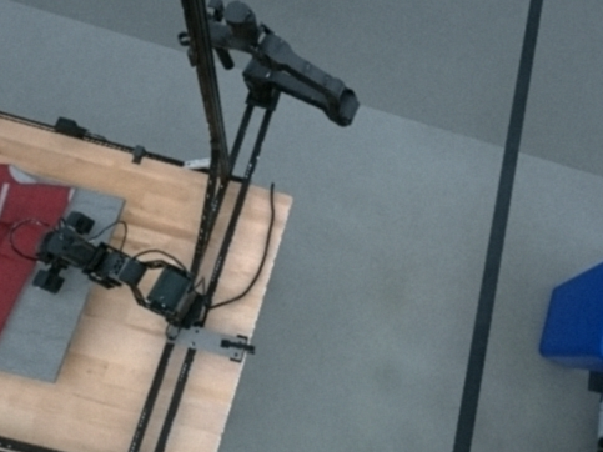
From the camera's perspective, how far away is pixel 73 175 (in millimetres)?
1440

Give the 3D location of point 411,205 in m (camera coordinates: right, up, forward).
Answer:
(0.496, 0.093, 2.382)

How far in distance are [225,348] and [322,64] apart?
1.66 metres

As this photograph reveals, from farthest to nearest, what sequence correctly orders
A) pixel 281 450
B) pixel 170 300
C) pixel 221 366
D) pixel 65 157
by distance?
pixel 281 450
pixel 65 157
pixel 221 366
pixel 170 300

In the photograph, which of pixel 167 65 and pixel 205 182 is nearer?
pixel 205 182

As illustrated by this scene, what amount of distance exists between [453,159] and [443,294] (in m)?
0.64

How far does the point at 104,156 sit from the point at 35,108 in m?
1.15

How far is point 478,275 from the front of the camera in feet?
7.60

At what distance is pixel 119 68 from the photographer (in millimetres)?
2456

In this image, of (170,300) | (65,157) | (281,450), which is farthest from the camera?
(281,450)

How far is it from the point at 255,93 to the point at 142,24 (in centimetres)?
139.4

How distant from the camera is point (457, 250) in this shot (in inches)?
92.15

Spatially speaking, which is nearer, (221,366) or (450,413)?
(221,366)

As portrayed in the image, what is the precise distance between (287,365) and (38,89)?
161.1 centimetres

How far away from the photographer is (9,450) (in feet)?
4.12

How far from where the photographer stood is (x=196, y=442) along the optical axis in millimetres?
1284

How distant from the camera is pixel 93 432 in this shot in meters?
1.28

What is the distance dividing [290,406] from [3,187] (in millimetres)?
1302

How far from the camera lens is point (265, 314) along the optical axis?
220.3 centimetres

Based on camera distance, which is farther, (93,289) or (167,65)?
(167,65)

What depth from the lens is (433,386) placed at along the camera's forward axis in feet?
7.13

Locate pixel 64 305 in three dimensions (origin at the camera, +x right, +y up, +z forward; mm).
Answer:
(-544, -181, 1275)

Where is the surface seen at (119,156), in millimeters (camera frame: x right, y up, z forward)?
(-488, 187, 1464)
